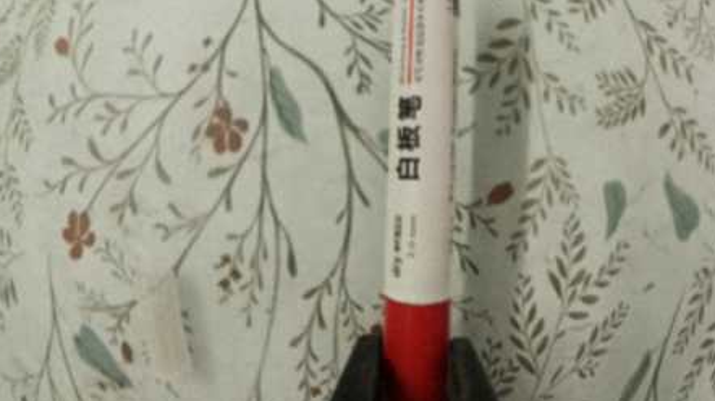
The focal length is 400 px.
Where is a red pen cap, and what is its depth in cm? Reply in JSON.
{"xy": [406, 353], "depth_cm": 8.6}
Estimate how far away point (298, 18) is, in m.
0.126
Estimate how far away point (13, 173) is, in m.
0.110
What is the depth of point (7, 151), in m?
0.109
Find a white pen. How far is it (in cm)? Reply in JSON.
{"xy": [426, 16], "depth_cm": 8.2}
